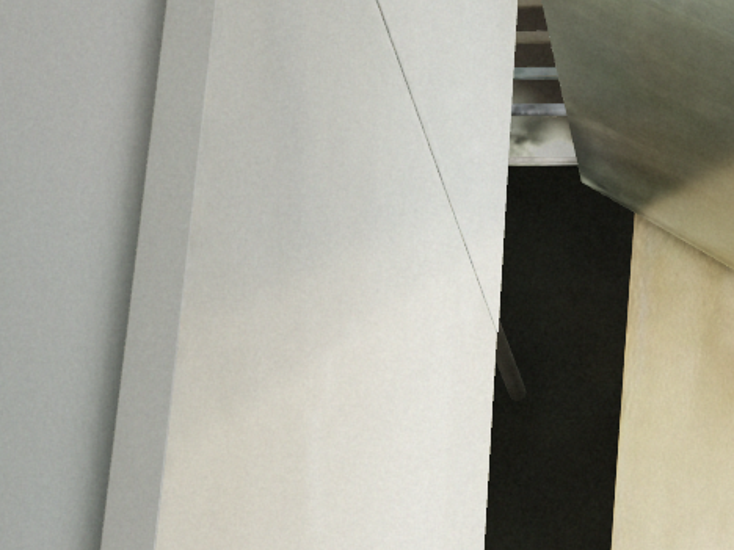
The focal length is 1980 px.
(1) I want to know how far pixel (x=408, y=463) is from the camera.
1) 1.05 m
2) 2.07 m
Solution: 1
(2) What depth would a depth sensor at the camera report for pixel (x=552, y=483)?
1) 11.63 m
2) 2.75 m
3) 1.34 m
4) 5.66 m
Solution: 2
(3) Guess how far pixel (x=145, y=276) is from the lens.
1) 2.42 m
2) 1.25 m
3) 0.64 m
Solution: 3
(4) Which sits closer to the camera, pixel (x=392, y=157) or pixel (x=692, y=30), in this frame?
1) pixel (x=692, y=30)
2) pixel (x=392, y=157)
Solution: 2
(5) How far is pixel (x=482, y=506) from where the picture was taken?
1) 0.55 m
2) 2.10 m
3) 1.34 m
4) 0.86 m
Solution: 3
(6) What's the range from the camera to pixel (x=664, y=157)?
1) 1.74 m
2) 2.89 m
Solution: 1
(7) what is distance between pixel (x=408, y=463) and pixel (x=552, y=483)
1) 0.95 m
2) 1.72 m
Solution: 2
